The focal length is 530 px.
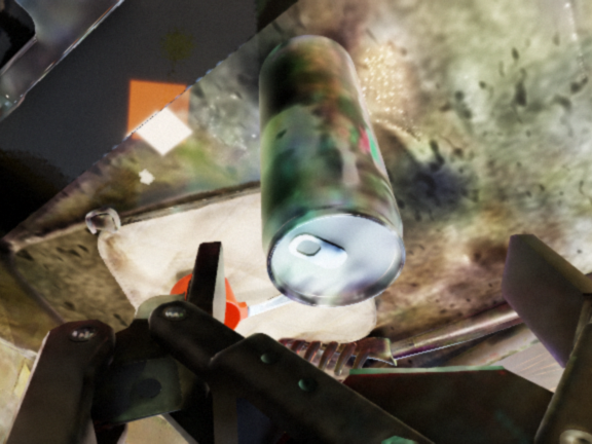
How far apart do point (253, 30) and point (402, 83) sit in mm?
98

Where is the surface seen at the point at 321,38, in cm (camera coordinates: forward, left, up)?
(29.3, -1.4, 10.1)

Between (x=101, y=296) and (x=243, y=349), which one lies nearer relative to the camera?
(x=243, y=349)

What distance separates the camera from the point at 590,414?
8.2cm

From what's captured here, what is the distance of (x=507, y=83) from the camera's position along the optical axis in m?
0.333

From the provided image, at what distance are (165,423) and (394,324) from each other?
295mm

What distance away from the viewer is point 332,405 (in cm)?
8.3

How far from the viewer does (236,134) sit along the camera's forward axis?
13.58 inches

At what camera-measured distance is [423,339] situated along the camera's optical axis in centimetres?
48.6

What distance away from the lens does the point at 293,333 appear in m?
0.483

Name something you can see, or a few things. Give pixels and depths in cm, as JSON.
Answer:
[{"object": "drink can", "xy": [312, 248], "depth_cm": 20.6}]

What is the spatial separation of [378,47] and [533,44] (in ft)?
0.297

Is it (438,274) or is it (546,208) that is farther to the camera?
(438,274)

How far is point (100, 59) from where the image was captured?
0.299 metres

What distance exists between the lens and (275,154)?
0.228 metres

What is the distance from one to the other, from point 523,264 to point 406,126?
0.684 ft

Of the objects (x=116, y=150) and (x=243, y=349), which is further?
(x=116, y=150)

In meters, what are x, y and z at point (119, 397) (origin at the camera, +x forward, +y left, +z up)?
(0.109, 0.037, -0.037)
